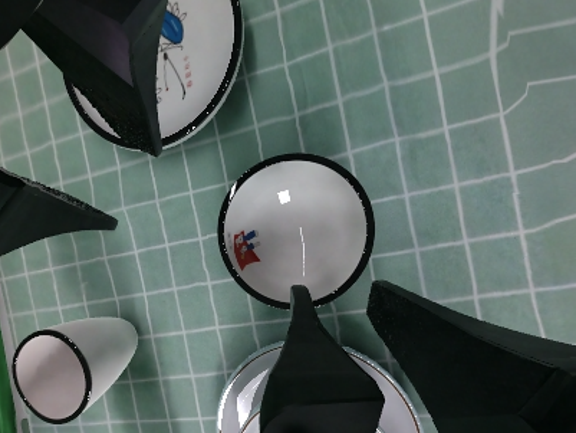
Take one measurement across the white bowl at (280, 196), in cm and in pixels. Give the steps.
Real size ≈ 11.2 cm
Edge pixels: (216, 231), (374, 231)
Size in pixels = 374 − 216 = 158 px
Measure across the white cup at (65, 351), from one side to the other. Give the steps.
Real size ≈ 7.0 cm
Edge pixels: (43, 329), (104, 391)
Size in pixels = √((104 − 43)² + (391 − 329)²) = 87 px
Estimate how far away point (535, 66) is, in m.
0.172
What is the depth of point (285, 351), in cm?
6.2
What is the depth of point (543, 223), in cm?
17.5
